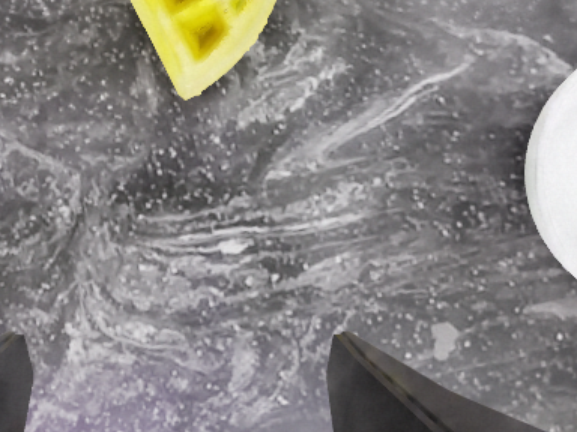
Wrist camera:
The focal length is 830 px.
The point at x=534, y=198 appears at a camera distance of 33.8 cm.
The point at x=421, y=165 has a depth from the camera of 37.4 cm.
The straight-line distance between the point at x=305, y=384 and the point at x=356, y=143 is 11.0 cm.
